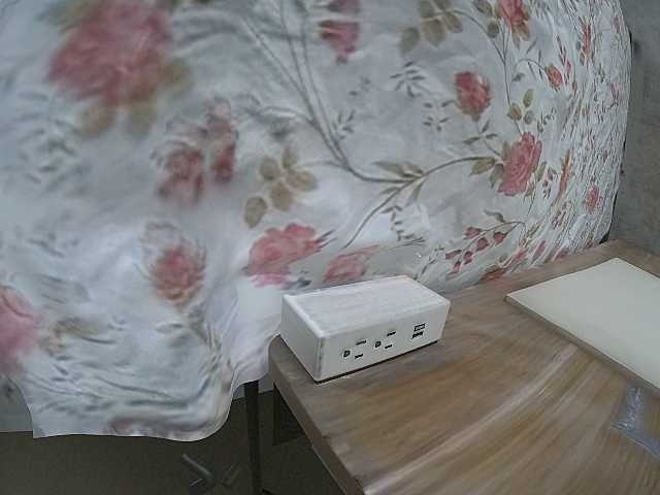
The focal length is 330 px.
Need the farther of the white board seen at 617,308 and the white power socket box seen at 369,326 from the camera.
The white board.
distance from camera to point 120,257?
Roughly 186 millimetres.
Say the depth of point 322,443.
Approximately 194 millimetres.
